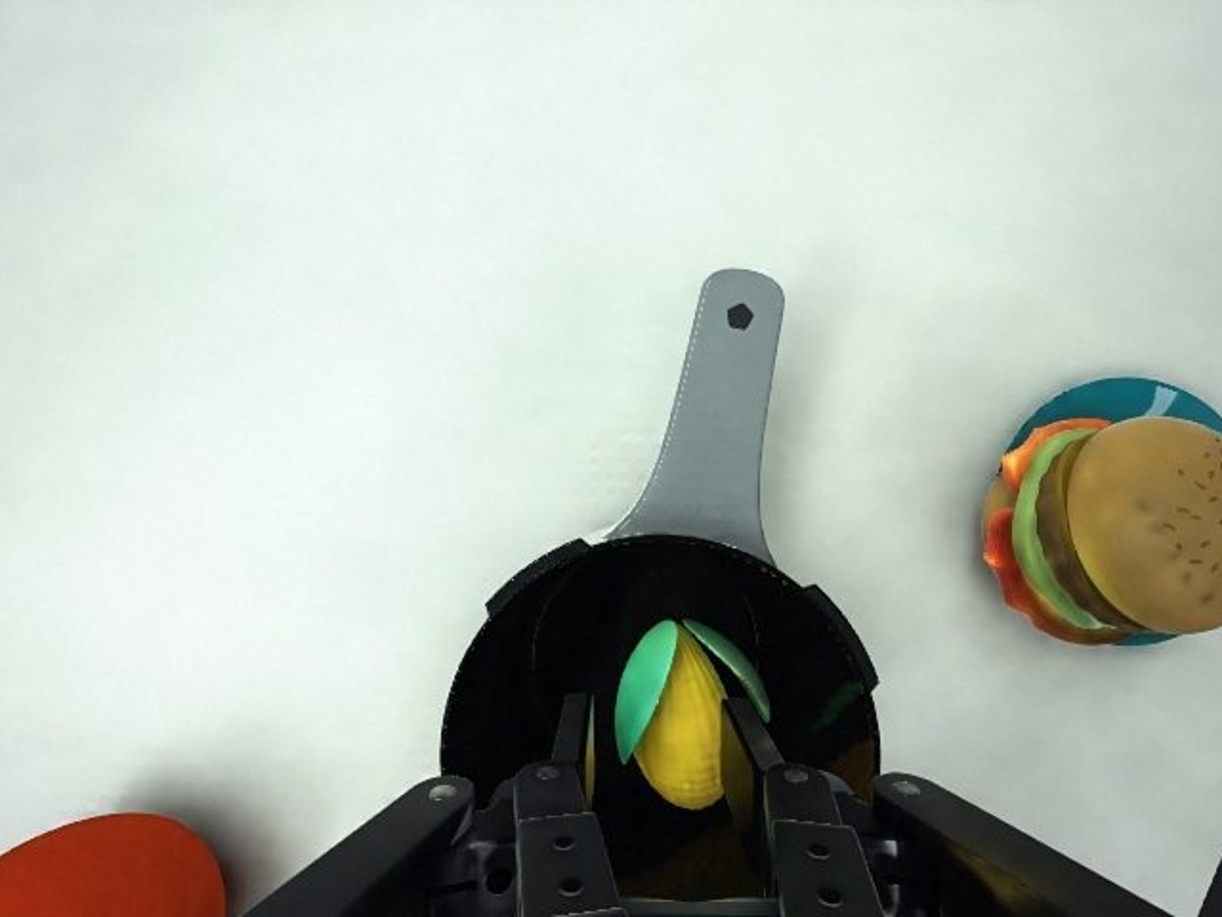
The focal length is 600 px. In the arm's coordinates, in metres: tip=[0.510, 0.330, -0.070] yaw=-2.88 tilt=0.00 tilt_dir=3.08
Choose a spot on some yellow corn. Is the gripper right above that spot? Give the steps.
Yellow corn: at (671, 719)
Spot straight below the gripper: (651, 706)
Gap right in the picture: about 0.006 m
Gap up in the picture: about -0.007 m
Picture right, in the arm's axes = (cos(yaw), sin(yaw)) = (cos(-2.88), sin(-2.88)) = (-0.966, -0.259)
Picture up, in the arm's axes = (-sin(yaw), cos(yaw)) = (0.259, -0.966)
Move = gap right * picture right + gap up * picture up = 0.006 * (-0.966, -0.259) + (-0.007) * (0.259, -0.966) = (-0.008, 0.005) m
Target = tip + move = (0.510, 0.330) + (-0.008, 0.005) = (0.502, 0.335) m
Length of the move = sqrt((-0.008)^2 + 0.005^2) = 0.009 m
Lined up (within 0.02 m)? 0.009 < 0.02, so yes
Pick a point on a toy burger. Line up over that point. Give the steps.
Toy burger: at (1173, 535)
Spot straight below the gripper: (651, 706)
Gap right in the picture: about 0.145 m
Gap up in the picture: about 0.052 m
Picture right, in the arm's axes = (cos(yaw), sin(yaw)) = (cos(-2.88), sin(-2.88)) = (-0.966, -0.259)
Picture up, in the arm's axes = (-sin(yaw), cos(yaw)) = (0.259, -0.966)
Move = gap right * picture right + gap up * picture up = 0.145 * (-0.966, -0.259) + 0.052 * (0.259, -0.966) = (-0.127, -0.088) m
Target = tip + move = (0.510, 0.330) + (-0.127, -0.088) = (0.383, 0.242) m
Length of the move = sqrt((-0.127)^2 + (-0.088)^2) = 0.155 m
Lined up before moving (within 0.02 m)? 0.155 >= 0.02, so no
